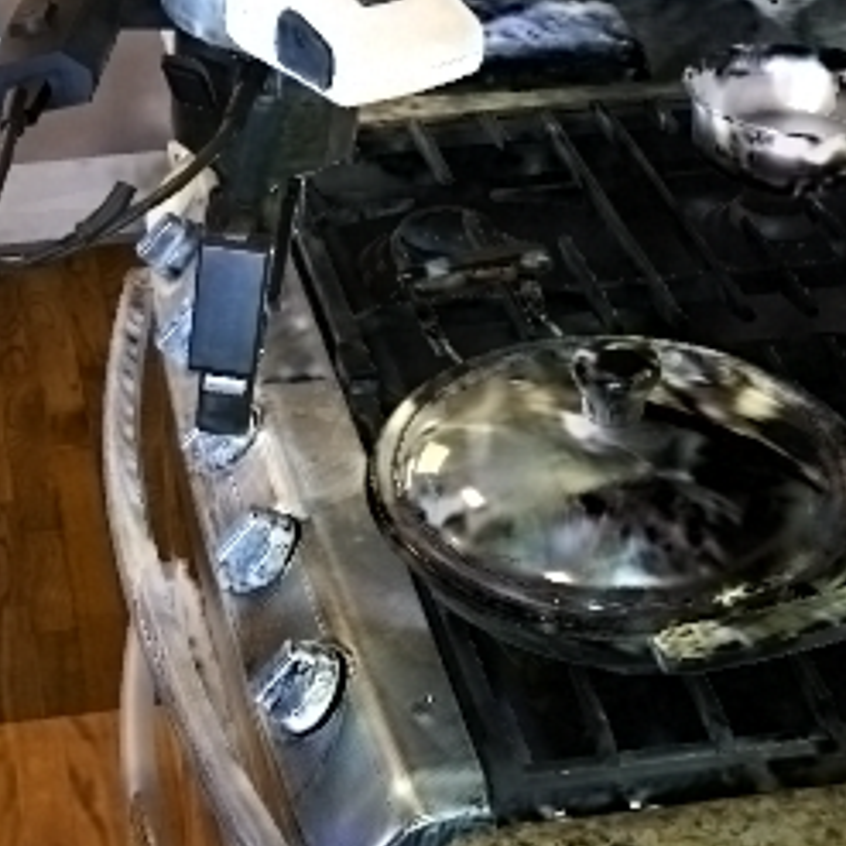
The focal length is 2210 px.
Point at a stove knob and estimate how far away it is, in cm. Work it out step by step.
Location: (299, 679)
Edge pixels: (271, 718), (325, 647)
Size in pixels = sqrt((325 - 271)**2 + (718 - 647)**2) = 89 px
Physical size ~ 4.8 cm
Distance = focal length * physical size / size in pixels = 2210 * 4.8 / 89 = 119.2 cm
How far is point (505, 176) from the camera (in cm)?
173.6
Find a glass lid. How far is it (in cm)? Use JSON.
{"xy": [583, 529], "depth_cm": 111.0}
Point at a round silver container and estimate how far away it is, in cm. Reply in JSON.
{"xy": [748, 131], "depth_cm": 155.1}
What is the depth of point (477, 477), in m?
1.151
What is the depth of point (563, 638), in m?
1.096
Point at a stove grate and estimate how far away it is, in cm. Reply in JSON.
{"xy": [724, 762], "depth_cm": 110.3}
